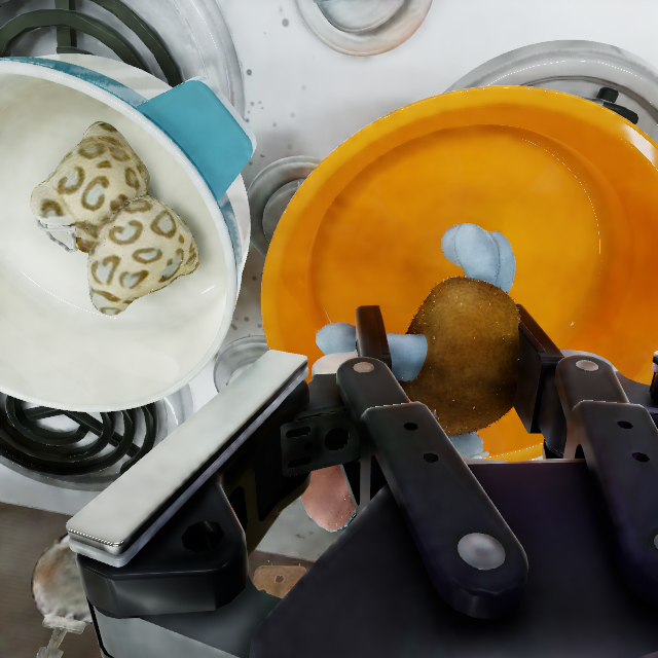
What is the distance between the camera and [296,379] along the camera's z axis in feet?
0.378

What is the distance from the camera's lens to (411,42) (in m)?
0.216

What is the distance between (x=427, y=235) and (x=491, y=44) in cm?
7.7

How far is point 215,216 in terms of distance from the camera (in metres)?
0.172

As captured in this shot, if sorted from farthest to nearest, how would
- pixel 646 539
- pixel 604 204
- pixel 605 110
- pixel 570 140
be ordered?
1. pixel 604 204
2. pixel 570 140
3. pixel 605 110
4. pixel 646 539

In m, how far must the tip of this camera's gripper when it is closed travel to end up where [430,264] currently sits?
0.078

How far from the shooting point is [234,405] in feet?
0.335

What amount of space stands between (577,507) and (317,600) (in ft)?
0.142

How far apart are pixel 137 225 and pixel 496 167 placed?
0.457 ft

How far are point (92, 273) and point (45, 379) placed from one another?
0.051 m

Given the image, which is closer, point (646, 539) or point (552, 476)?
point (646, 539)

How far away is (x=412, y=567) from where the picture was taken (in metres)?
0.076

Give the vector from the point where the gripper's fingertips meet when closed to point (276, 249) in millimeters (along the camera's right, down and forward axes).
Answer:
(-52, -29, 30)

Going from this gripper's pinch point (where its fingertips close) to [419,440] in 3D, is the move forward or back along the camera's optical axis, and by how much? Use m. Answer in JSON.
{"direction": "back", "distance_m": 0.079}

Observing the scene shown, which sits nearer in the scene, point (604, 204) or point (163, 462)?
point (163, 462)

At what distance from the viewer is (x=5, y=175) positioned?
0.739 ft

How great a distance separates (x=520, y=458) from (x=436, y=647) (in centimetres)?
19.4

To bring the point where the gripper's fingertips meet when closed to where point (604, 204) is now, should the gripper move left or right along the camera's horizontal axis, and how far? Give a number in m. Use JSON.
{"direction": "right", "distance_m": 0.077}

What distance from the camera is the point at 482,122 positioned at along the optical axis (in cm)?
19.0

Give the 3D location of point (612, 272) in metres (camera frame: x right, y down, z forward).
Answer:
(0.119, -0.024, 0.233)

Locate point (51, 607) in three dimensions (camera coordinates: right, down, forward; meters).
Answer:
(-0.132, 0.132, 0.264)

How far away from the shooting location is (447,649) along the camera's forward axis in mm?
65

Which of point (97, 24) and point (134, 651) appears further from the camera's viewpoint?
point (97, 24)

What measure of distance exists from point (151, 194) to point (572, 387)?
180 mm

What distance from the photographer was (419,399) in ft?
0.487

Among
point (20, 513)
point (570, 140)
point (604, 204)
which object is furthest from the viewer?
point (20, 513)

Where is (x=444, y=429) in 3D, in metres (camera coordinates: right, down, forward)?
(0.031, 0.027, 0.150)
